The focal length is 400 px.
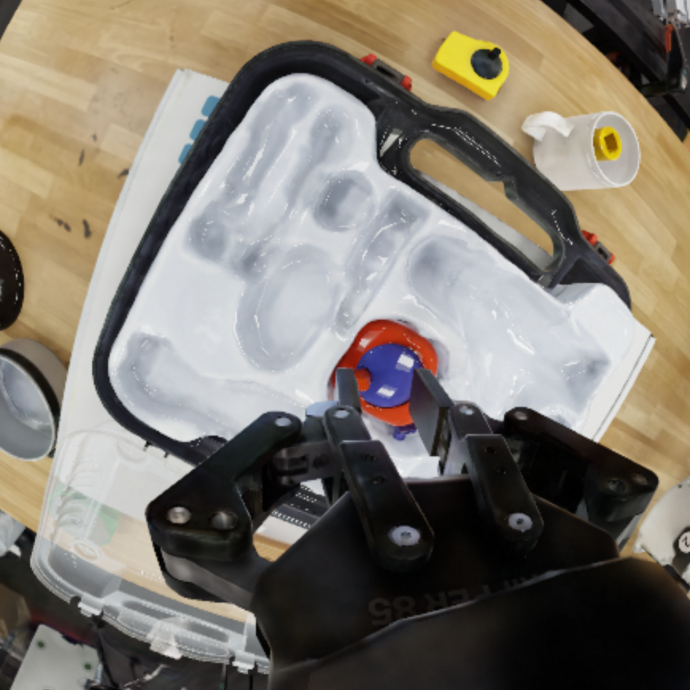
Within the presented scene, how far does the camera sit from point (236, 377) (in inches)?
7.50

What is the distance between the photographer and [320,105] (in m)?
0.159

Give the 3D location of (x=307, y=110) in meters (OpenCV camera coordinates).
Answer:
(-0.016, -0.109, 0.161)

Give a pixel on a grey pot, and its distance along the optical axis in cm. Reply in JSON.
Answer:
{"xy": [11, 414], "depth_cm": 33.6}

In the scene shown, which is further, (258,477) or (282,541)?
(282,541)

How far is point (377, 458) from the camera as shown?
0.313 feet

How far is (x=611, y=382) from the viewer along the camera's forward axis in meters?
0.286

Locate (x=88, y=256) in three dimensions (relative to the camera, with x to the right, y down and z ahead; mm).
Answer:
(-238, -77, 306)

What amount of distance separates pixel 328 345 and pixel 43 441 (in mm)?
364

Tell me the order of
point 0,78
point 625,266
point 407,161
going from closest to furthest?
point 407,161 → point 0,78 → point 625,266

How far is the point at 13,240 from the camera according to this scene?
28.8 centimetres

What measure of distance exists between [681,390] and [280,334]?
622 millimetres

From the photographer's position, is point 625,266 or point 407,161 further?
point 625,266

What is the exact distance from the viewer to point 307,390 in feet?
0.645

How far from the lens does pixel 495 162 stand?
18.6 centimetres

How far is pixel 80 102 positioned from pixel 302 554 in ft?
1.293

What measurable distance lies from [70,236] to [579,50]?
55.7 centimetres

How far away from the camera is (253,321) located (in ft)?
0.628
